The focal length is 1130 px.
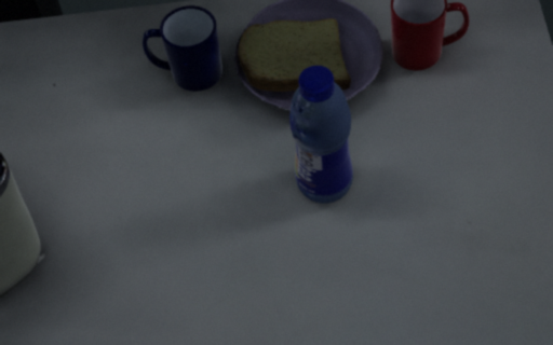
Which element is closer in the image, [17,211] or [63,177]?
[17,211]

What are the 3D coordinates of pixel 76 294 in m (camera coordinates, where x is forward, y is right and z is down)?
(1.377, -0.243, 0.149)

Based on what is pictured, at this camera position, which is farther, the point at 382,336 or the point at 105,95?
the point at 105,95

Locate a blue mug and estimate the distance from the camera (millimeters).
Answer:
(185, 44), 1551 millimeters

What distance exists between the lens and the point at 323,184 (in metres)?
1.381

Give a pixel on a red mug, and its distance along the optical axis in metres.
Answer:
(412, 47), 1.490 metres

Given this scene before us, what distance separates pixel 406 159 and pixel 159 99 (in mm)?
346

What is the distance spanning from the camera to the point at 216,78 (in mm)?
1535

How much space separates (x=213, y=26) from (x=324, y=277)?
0.364 meters

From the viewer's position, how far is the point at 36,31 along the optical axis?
1.623 meters

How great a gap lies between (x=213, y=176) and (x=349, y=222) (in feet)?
0.620

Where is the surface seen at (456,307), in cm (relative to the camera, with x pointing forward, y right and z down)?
(133.0, 21.1, 15.9)

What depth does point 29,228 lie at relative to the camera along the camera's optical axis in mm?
1346

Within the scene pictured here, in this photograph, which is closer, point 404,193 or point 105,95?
point 404,193

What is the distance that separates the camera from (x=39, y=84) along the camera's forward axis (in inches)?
61.70

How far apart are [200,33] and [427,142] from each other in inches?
13.44

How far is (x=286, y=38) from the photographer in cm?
153.2

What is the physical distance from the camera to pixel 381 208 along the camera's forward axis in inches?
55.65

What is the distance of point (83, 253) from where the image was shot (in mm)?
1409

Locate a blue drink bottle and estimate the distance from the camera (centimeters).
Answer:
(329, 130), 129.7 centimeters
